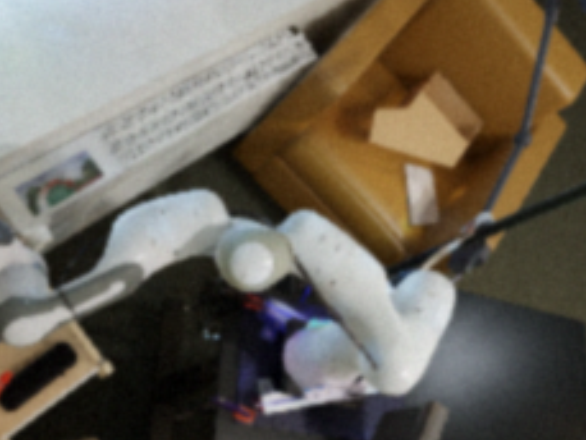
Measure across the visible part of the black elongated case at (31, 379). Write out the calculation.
True span ≈ 18.1 cm
Endpoints: (0, 404), (73, 348)
Span in the image = √((73 - 0)² + (404 - 348)²) = 92 px
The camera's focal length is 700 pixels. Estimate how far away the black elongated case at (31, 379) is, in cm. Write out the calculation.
Distance = focal length × true span / span in the image = 700 × 18.1 / 92 = 137.7 cm
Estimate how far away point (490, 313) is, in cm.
194.7
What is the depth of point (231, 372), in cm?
155.3
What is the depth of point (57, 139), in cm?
156.9
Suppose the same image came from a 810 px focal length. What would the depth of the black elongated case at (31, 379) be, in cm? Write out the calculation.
Distance = focal length × true span / span in the image = 810 × 18.1 / 92 = 159.4 cm
